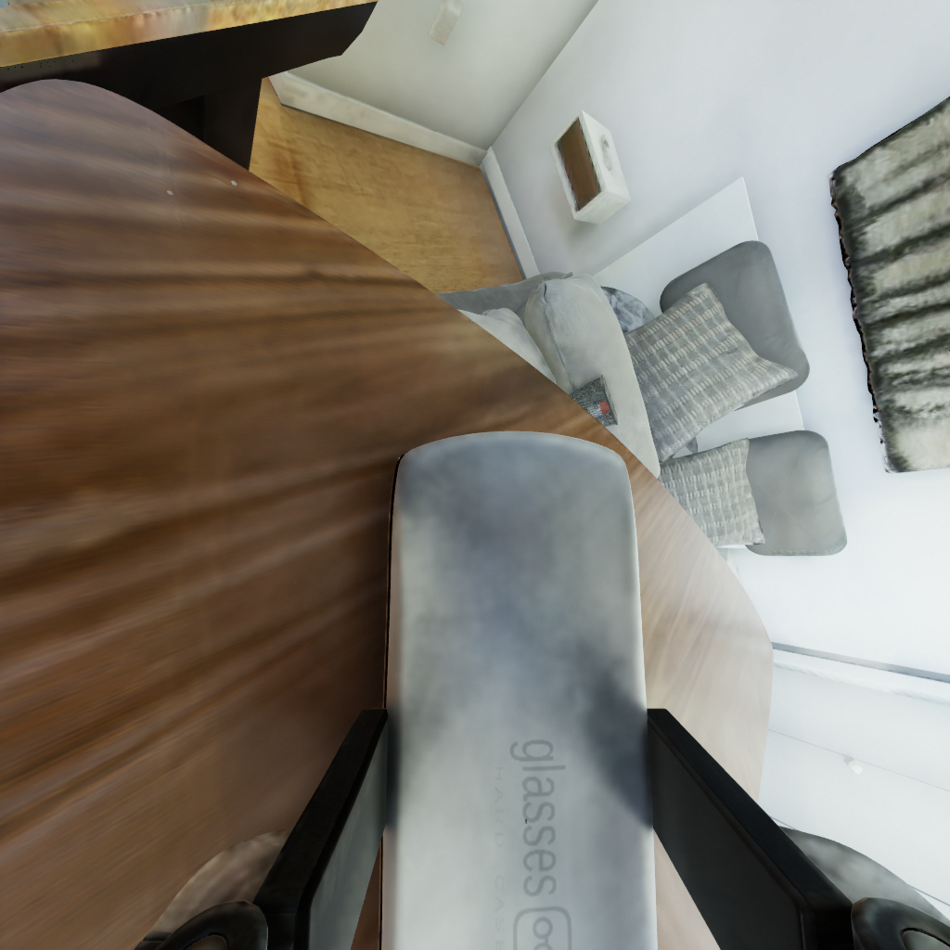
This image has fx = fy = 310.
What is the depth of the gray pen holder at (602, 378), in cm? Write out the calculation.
True span ≈ 10.5 cm
Opposite edges: (586, 385), (609, 425)
Span in the image = √((609 − 586)² + (425 − 385)²) = 46 px
Distance = focal length × true span ÷ span in the image = 310 × 10.5 ÷ 46 = 70.8 cm
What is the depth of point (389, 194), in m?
1.37
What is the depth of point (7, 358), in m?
0.06
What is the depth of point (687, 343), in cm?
115.4
